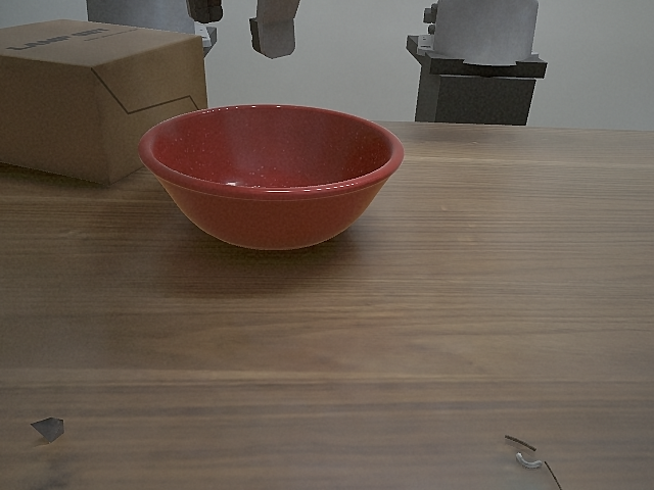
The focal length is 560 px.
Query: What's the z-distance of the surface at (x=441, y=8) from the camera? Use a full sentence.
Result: The range from the camera to the surface at (x=441, y=8) is 80.9 centimeters.
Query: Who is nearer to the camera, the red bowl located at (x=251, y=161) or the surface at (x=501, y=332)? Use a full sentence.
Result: From the camera's viewpoint, the closer of the red bowl located at (x=251, y=161) and the surface at (x=501, y=332) is the surface at (x=501, y=332).
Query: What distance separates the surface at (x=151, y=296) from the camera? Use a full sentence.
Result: Relative to the camera, the surface at (x=151, y=296) sits at a depth of 29.4 centimeters.
